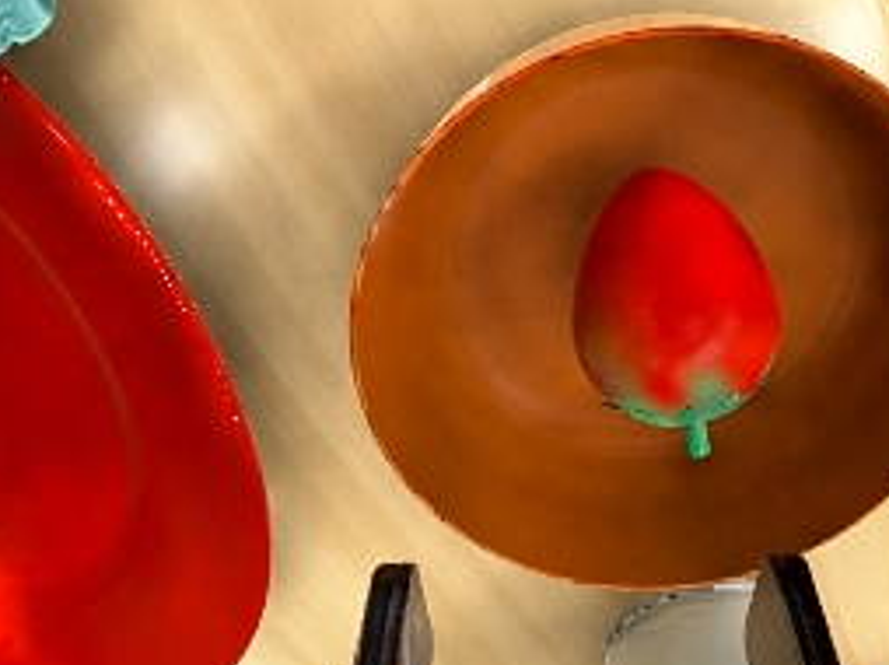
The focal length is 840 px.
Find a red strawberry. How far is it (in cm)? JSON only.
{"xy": [670, 257], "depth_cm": 14.4}
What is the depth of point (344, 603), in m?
0.24
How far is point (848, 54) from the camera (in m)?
0.17
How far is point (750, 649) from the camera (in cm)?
11.9
